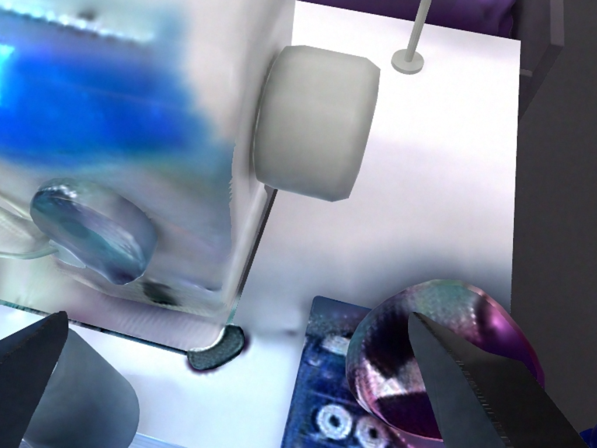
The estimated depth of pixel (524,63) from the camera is 65 centimeters.
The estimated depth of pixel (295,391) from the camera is 35 centimeters.
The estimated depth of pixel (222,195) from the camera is 24 centimeters.
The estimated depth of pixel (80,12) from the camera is 22 centimeters.
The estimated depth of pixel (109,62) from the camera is 22 centimeters.
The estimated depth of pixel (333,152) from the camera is 25 centimeters.
